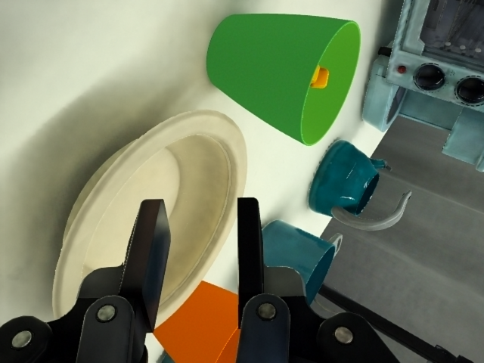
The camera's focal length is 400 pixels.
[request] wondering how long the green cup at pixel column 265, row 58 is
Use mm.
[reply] 101
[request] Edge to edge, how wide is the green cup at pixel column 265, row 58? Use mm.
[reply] 65
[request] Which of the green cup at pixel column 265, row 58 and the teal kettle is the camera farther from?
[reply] teal kettle
